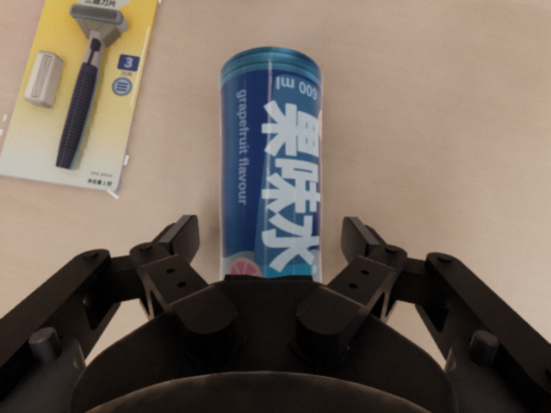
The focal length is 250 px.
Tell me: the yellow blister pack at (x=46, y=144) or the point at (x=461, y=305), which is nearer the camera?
The point at (x=461, y=305).

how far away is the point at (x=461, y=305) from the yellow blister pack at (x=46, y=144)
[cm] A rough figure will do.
27 cm.

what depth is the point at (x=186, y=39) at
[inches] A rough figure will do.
8 in.

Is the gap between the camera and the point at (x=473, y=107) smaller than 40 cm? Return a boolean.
True

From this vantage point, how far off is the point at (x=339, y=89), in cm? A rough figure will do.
20 cm.

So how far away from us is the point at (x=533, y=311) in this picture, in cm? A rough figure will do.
18 cm.

